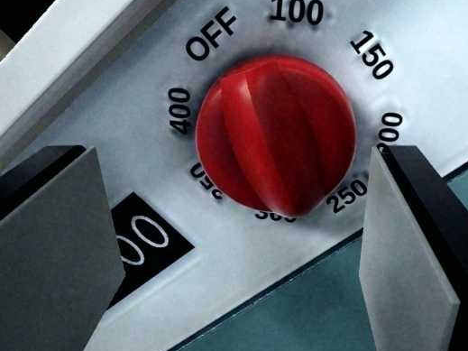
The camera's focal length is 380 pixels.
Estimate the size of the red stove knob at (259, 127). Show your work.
True span ≈ 3.7 cm
Opposite edges: (201, 108), (353, 159)
Span in pixels = √((353 - 201)² + (159 - 108)²) = 160 px
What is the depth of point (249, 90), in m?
0.079
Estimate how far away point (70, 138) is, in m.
0.099
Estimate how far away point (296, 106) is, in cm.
8.4
